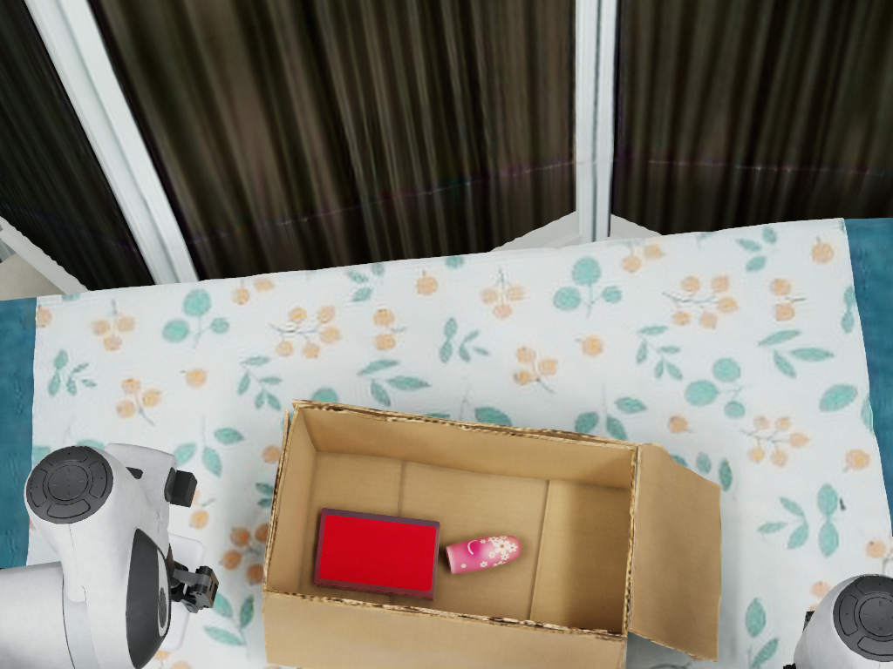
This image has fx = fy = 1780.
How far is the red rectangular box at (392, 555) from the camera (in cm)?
188.3
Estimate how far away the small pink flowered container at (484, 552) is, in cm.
185.0
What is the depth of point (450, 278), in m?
2.013
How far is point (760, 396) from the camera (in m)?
1.932
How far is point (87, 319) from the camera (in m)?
2.021
